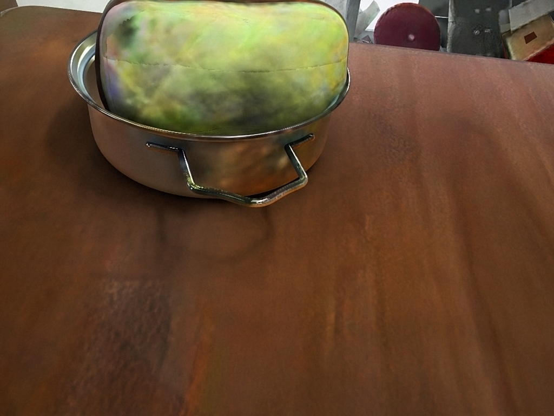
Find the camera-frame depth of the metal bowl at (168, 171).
roughly 19.4 cm
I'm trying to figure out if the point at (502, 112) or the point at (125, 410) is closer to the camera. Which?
the point at (125, 410)
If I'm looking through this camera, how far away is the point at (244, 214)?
roughly 20.0 cm
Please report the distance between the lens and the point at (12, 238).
roughly 18.1 cm
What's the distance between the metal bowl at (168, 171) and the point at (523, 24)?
roughly 129.6 cm
